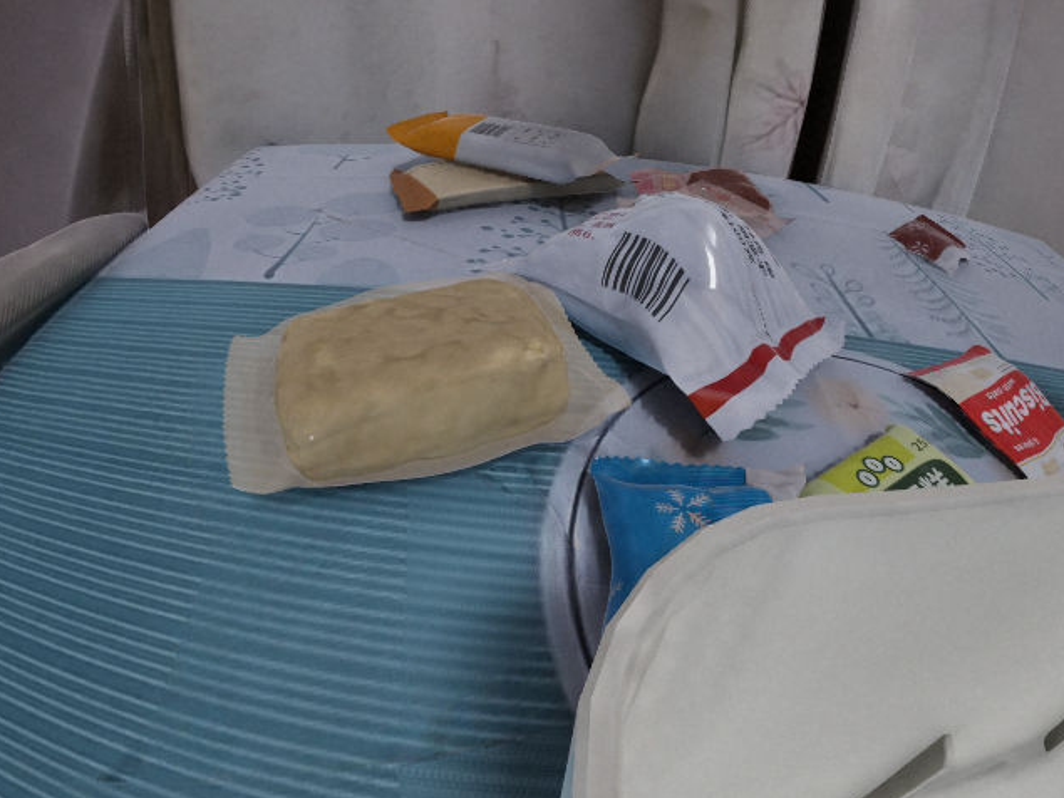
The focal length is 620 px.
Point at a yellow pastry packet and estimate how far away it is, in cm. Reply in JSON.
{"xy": [503, 394], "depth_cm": 15.0}
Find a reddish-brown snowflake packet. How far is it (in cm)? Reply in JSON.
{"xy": [922, 233], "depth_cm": 32.5}
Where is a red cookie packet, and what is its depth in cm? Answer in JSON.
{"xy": [982, 373], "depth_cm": 19.6}
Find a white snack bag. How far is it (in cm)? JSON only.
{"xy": [743, 342], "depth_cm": 17.0}
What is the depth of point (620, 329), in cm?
19.5
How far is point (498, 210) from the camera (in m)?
0.315
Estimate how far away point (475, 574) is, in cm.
13.9
